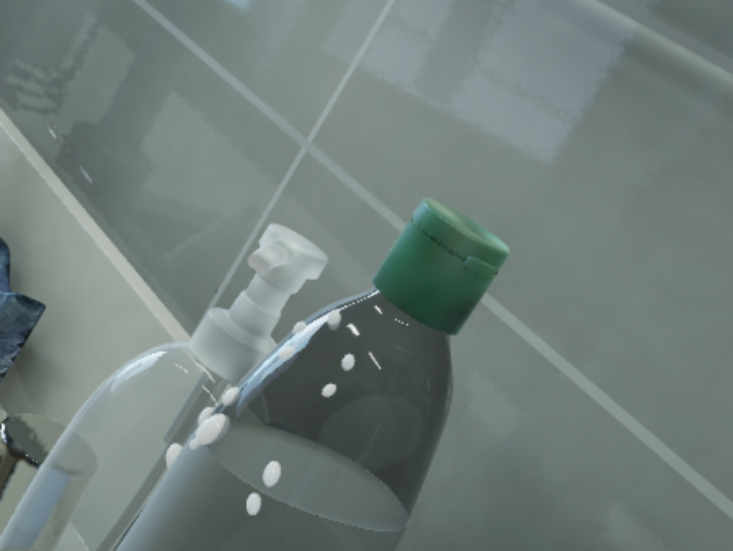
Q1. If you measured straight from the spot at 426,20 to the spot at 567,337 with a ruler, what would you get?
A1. 14.8 cm.

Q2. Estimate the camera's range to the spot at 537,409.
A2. 41.5 cm.

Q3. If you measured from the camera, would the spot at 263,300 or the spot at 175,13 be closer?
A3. The spot at 263,300.

